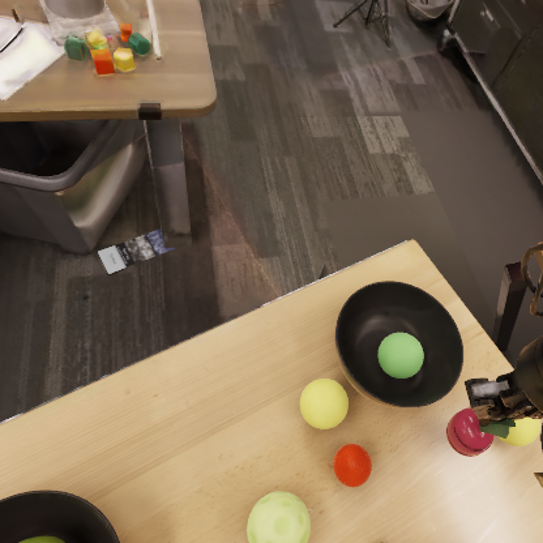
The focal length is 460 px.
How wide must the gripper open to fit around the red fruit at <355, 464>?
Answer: 4.4 cm
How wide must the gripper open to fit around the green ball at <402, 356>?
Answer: 5.8 cm
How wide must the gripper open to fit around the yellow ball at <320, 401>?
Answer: 5.6 cm
